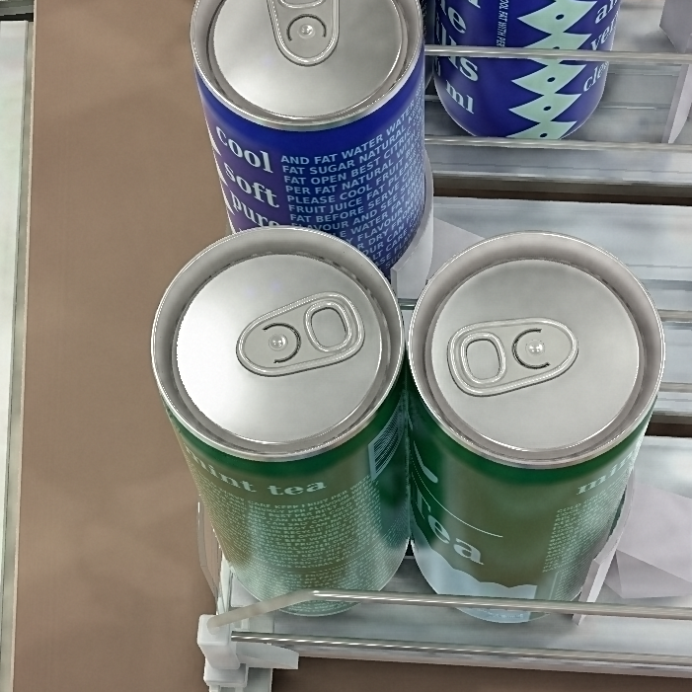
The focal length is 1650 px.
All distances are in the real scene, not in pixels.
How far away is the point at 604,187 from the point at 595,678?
14.9cm

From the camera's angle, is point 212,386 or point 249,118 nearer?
point 212,386

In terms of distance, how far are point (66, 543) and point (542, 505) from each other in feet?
0.580

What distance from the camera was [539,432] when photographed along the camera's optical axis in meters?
0.330

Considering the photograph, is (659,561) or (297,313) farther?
(659,561)

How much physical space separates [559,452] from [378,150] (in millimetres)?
87

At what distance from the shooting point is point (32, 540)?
18.63 inches

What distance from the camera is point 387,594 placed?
37.5 cm

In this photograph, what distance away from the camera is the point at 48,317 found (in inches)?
19.72

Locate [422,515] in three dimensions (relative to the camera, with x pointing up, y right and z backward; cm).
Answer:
(-4.1, 1.9, -39.7)

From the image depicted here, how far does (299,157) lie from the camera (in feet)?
1.206

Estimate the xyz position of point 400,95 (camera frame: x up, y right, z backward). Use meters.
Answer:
(0.056, 0.012, -0.366)

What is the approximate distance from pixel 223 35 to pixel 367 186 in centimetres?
4.9

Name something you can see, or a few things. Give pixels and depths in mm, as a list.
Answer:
- green beverage can (277, 477): 336 mm

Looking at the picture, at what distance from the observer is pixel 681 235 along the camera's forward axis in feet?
1.612

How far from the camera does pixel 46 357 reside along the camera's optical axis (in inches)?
19.51

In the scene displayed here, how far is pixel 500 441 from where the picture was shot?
1.082ft

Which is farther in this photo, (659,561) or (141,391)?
(141,391)
